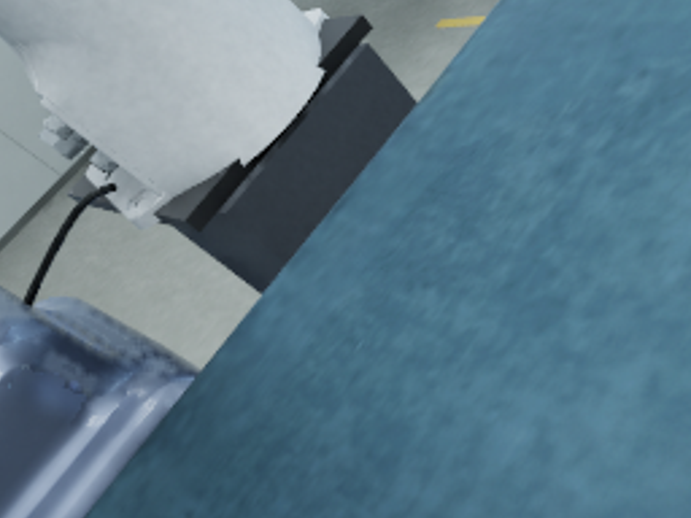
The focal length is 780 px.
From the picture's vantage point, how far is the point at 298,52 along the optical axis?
510 mm

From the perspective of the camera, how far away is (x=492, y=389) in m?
0.252

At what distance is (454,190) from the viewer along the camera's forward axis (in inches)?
13.47

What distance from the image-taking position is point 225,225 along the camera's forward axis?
51.3 cm

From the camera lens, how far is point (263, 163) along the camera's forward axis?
1.636 ft

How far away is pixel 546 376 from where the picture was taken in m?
0.240

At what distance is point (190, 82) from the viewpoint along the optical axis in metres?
0.482

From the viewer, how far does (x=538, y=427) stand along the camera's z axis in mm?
229
